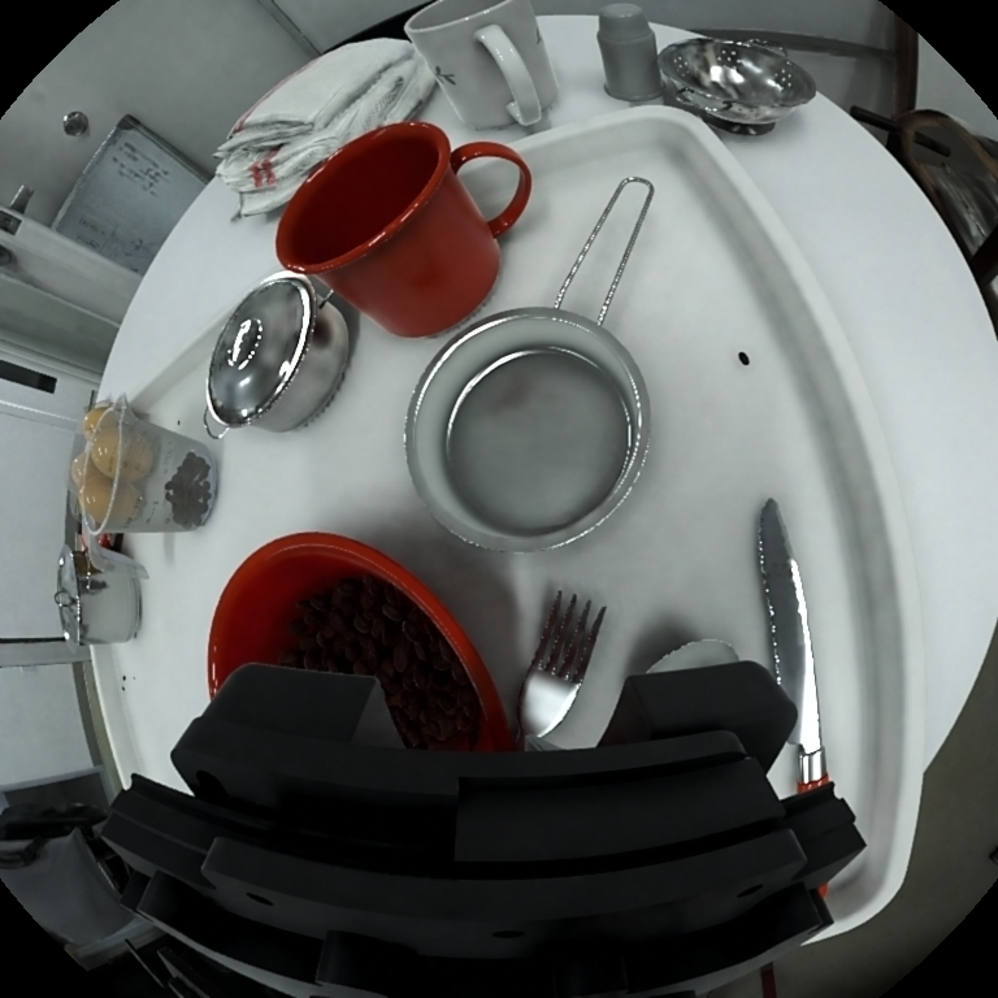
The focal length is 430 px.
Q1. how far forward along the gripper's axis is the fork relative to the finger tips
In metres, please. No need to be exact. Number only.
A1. 0.03

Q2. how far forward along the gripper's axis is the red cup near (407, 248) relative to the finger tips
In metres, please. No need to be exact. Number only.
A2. 0.07

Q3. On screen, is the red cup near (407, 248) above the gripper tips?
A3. yes

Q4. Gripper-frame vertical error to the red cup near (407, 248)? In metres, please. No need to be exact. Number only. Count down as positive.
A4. -0.18

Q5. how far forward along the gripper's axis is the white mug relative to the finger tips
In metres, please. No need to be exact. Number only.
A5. 0.12

